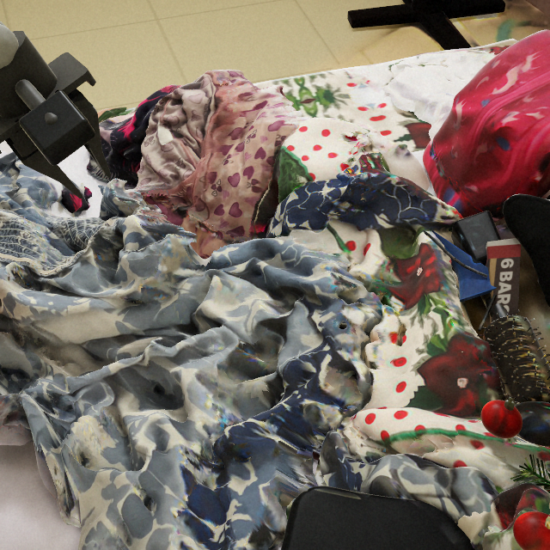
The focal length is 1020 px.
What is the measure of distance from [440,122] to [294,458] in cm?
55.4

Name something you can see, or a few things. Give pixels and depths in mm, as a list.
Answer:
- dark blue floral strip (313,206): 1067 mm

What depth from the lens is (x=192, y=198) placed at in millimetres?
1148

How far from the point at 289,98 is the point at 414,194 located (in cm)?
37.5

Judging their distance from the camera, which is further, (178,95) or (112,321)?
(178,95)

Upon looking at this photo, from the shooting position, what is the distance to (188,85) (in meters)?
1.197

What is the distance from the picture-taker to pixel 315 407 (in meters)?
0.941

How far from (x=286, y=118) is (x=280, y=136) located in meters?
0.029

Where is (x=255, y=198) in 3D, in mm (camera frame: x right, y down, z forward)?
(-21, -84, 1121)

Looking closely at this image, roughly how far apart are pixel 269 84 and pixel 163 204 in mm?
337

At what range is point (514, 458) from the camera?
2.765 ft

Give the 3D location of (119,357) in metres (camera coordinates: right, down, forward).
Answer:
(-0.152, 0.081, 1.003)

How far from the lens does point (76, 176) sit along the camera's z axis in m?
1.265

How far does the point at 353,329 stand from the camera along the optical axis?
973mm

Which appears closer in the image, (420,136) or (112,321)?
(112,321)

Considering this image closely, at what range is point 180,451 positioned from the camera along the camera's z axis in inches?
35.30

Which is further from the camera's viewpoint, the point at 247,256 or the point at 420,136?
the point at 420,136

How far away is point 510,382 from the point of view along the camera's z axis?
35.67 inches
